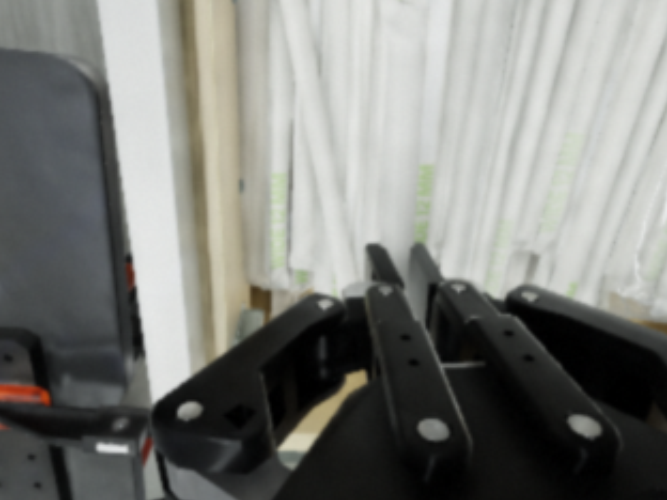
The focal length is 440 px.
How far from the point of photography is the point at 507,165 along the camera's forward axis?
239 mm

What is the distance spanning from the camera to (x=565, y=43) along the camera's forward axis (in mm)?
220

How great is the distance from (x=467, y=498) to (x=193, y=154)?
0.506 ft

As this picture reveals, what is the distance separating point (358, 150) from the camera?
229 mm

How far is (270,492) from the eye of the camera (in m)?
0.077

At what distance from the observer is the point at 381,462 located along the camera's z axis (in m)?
0.075

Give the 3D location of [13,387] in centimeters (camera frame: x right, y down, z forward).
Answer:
(-18.5, 8.0, 25.2)

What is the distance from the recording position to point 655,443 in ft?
0.262

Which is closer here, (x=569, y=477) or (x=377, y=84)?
(x=569, y=477)

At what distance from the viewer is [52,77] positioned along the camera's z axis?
0.680ft

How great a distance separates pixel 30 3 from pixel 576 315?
1072 millimetres

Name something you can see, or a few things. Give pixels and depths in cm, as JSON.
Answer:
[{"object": "wrapped straw", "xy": [407, 67], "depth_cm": 13.8}]

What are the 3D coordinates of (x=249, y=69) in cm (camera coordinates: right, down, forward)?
(-4.1, -8.7, 21.2)

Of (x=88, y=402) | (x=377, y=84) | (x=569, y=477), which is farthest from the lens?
(x=88, y=402)

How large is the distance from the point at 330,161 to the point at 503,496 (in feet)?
0.577

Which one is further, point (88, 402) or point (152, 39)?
point (88, 402)

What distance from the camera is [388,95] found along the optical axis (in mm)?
144
